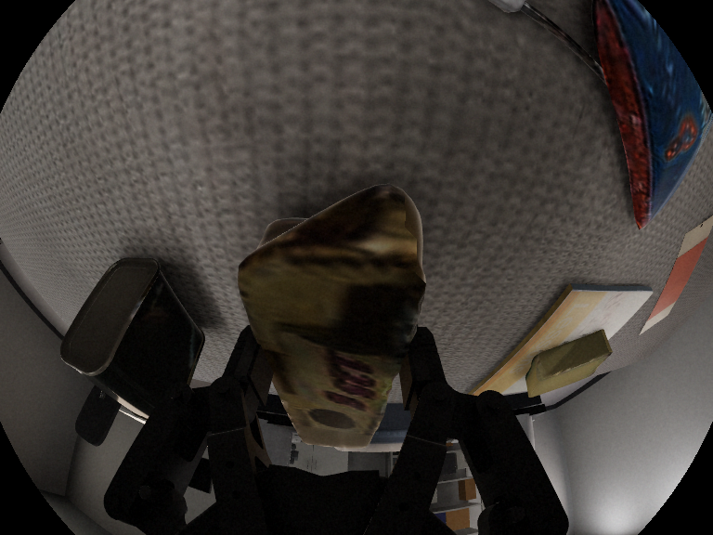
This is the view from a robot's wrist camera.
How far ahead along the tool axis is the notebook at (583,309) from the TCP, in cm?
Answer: 3.3 centimetres.
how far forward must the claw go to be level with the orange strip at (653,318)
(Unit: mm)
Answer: 44 millimetres forward.
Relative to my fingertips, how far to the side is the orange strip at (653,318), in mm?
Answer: Just about 411 millimetres right.
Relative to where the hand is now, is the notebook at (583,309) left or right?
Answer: Hmm, right.
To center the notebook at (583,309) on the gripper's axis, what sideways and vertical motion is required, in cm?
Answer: Move 19.3 centimetres right and 2.5 centimetres down.
